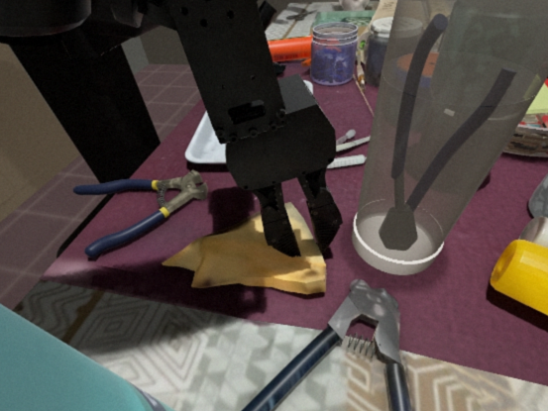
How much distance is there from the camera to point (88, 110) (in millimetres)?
721

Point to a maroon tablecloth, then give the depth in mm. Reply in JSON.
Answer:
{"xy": [105, 225], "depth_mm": 400}

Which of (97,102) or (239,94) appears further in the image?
(97,102)

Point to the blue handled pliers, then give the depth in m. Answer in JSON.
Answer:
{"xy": [184, 183], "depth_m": 0.429}

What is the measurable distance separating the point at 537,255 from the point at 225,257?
0.300 meters

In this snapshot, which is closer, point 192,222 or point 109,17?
point 192,222

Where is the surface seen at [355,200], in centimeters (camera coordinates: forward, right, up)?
(40.3, 11.5, 0.7)

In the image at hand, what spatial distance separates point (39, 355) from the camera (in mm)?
97

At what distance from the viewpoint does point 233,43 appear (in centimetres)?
13.3

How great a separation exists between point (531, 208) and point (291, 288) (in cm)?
32.3

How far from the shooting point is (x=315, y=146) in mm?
207

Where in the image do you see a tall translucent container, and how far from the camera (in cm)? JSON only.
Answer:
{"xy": [402, 239], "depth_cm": 27.0}

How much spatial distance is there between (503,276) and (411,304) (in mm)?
85

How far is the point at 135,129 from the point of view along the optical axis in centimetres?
81.0

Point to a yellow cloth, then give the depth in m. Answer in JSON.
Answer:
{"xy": [243, 265], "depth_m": 0.313}

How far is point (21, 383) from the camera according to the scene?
0.085 meters

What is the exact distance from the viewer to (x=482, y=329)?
0.268 metres

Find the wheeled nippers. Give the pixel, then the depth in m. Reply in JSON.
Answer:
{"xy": [367, 309], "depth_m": 0.272}

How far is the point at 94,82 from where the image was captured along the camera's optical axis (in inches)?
26.33

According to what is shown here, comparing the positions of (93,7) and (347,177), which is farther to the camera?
(93,7)

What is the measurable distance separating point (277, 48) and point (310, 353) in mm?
752

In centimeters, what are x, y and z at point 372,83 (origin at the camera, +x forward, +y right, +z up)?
(65.7, 22.2, 27.6)
